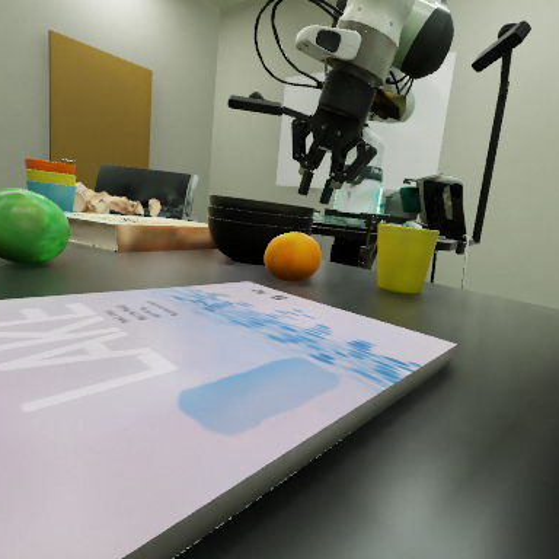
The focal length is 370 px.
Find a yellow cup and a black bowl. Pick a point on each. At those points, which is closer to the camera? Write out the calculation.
Yellow cup: pixel (409, 272), depth ≈ 44.8 cm
Black bowl: pixel (280, 208), depth ≈ 52.5 cm
Depths: 44.8 < 52.5
Closer to the camera: yellow cup
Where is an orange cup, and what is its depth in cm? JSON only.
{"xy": [47, 168], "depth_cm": 67.3}
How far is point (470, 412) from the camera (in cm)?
18.3
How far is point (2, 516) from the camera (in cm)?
8.1
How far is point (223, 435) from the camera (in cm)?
11.7
